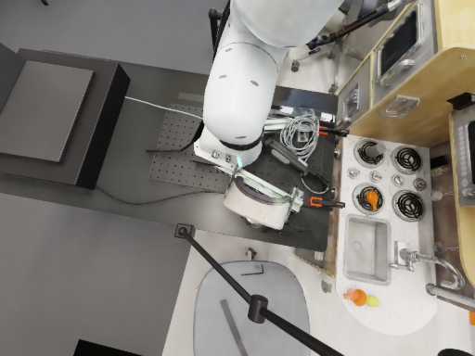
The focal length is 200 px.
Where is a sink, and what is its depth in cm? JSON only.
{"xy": [358, 238], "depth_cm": 86.8}
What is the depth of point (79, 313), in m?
1.213
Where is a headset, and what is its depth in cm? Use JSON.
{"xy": [240, 202], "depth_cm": 52.7}
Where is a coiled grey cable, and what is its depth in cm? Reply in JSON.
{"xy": [314, 146], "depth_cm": 69.6}
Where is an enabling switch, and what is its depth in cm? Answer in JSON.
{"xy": [268, 143], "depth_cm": 67.4}
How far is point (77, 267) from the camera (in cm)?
127.1
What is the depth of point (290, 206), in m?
0.538
